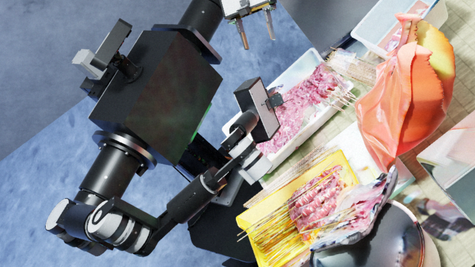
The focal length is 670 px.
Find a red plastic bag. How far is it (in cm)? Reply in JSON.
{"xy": [406, 88], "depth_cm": 154.5}
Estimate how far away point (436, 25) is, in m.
1.892
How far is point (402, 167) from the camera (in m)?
1.763
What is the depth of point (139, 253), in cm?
152.9
